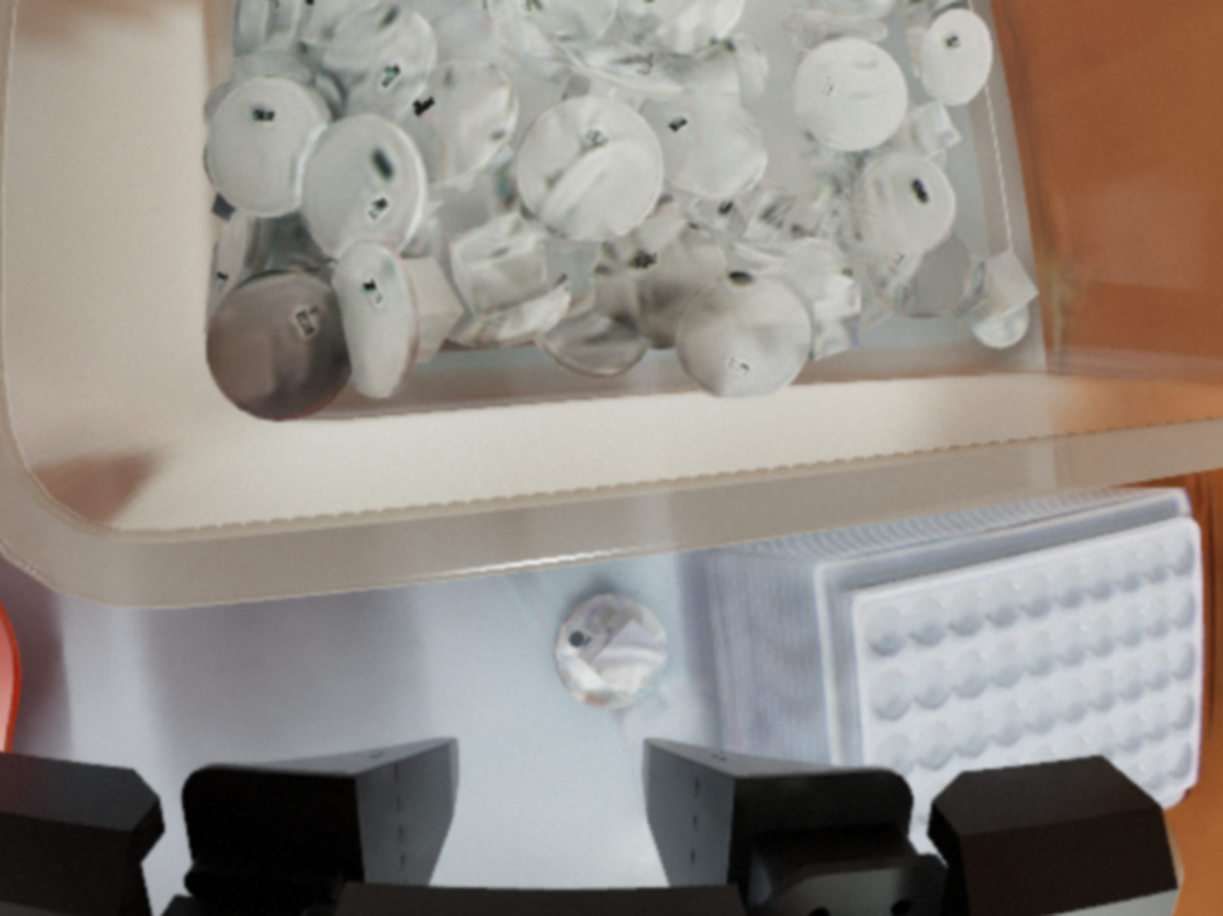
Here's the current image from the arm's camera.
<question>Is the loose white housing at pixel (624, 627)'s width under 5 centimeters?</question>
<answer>Yes.</answer>
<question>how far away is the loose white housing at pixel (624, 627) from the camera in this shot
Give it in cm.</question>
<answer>24.8</answer>
